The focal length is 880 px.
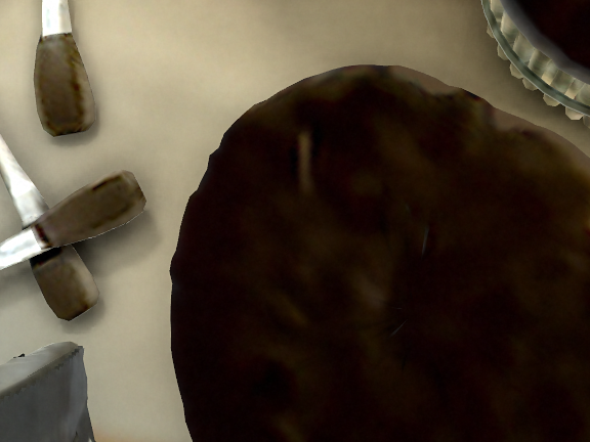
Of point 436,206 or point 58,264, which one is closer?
point 436,206

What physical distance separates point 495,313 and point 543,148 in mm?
24

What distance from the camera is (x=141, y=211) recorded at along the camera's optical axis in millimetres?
159

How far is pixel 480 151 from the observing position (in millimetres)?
119

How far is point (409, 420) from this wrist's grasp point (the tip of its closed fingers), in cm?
0.8

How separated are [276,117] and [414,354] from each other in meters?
0.04

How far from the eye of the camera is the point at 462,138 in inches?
4.72

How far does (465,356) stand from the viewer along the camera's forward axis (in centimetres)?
11.3

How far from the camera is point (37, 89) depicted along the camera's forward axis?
6.60 inches

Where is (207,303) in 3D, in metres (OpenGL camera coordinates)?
(-0.011, -0.011, -0.116)

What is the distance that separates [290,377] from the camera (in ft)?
0.38

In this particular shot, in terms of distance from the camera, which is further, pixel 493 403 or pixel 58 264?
pixel 58 264

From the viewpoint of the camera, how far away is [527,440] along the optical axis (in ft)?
0.37

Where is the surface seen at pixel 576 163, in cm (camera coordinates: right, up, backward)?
(3.8, 0.8, -11.9)

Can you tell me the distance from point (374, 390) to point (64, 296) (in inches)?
2.75

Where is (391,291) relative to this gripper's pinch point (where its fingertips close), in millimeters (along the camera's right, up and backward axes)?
(-2, 11, -8)

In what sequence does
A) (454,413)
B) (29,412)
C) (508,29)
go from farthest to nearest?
(508,29) > (454,413) > (29,412)

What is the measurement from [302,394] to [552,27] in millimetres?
62

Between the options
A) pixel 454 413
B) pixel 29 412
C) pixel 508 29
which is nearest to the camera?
pixel 29 412

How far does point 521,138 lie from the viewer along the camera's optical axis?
0.12 m

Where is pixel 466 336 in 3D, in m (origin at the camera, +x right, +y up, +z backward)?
(0.022, -0.015, -0.114)

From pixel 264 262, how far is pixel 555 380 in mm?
41

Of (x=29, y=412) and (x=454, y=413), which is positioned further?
(x=454, y=413)

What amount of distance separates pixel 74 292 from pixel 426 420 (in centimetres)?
7.4

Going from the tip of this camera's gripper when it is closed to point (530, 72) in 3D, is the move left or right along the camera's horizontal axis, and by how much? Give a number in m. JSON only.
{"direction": "right", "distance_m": 0.027}

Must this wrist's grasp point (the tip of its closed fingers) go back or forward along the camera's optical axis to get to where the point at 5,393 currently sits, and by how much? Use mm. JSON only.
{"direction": "back", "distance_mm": 26}

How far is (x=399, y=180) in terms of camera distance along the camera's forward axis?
11.8 cm
